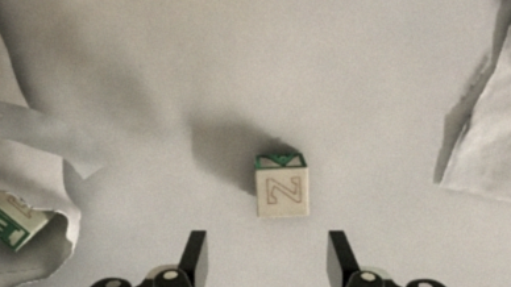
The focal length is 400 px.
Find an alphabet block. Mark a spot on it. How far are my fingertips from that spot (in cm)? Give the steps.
Where the fingertips would meet: pixel (267, 244), depth ≈ 19.2 cm
Alphabet block: pixel (289, 174), depth ≈ 22.2 cm
Forward = object depth − fingertip depth = 22.2 − 19.2 = 3.0 cm
Right of the fingertips ≈ 1.2 cm
Down from the fingertips ≈ -3.3 cm
Straight-line distance = √(forward² + right² + down²) = √(3.0² + 1.2² + (-3.3)²) = 4.6 cm
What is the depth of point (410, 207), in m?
0.262
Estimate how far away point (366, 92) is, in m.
0.240
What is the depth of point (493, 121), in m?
0.242
